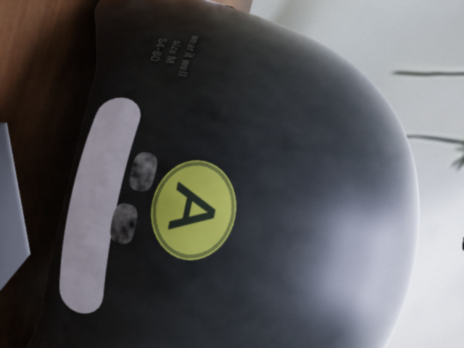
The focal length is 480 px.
Taken left-right from the claw, pixel <394, 135> is located 60 mm to the right.
The lateral and vertical move bringing the gripper in line with pixel <1, 293> is 89 mm to the left and 67 mm down.
Relative to my fingers, pixel <369, 273> is on my right.
Along where the gripper points, the separation between its tips and pixel <369, 273> is 54 mm.
